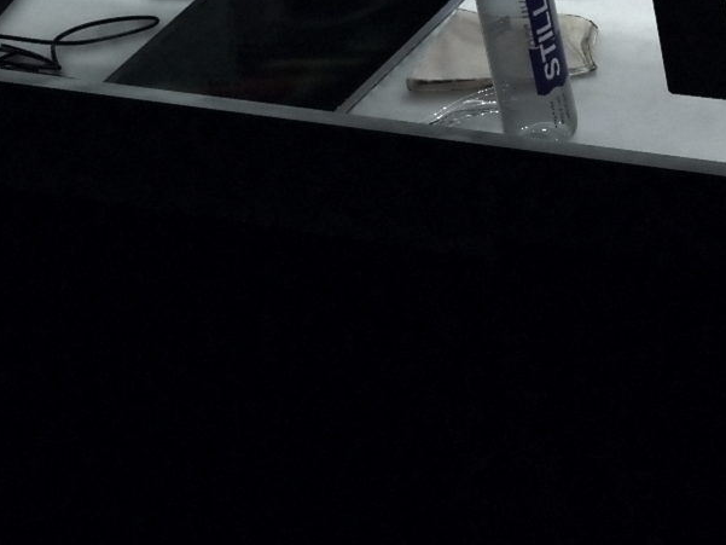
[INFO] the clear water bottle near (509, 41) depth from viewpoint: 3.47 m
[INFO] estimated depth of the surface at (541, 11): 3.46 m
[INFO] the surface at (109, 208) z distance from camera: 3.90 m
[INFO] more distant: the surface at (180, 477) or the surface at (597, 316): The surface at (180, 477)
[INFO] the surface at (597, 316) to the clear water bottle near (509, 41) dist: 0.27 m
